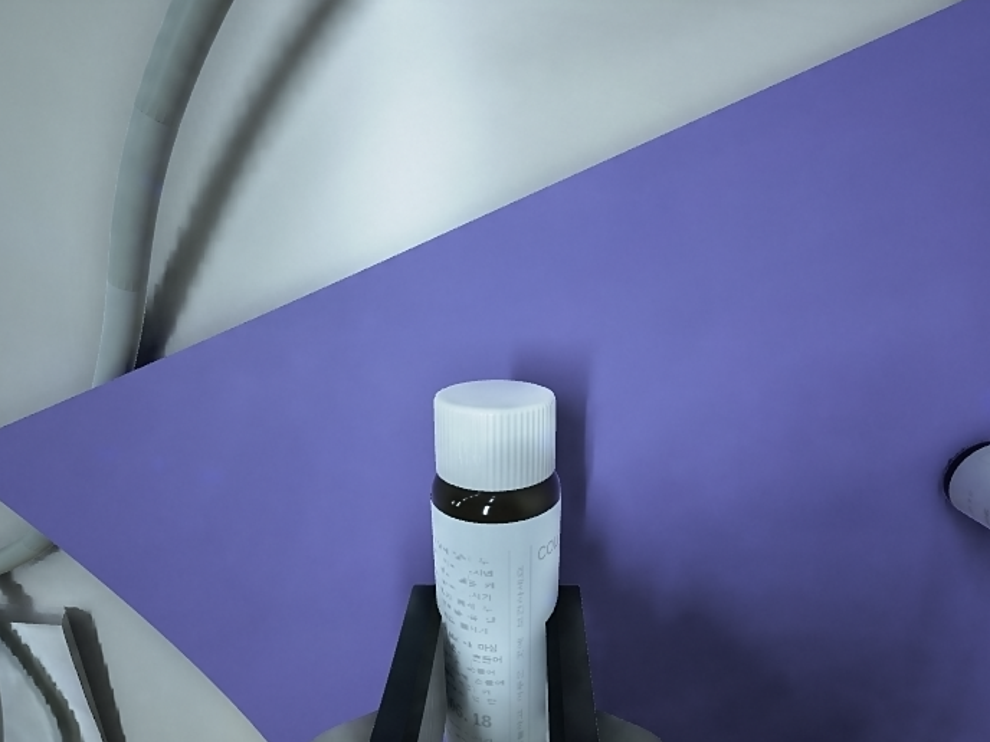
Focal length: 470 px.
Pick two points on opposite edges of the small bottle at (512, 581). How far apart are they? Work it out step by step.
Physical size ≈ 2.2 cm
Edges: (436, 581), (557, 581)
Size in pixels = 557 - 436 = 121 px
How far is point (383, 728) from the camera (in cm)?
7.0
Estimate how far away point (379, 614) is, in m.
0.156
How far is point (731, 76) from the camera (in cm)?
10.9
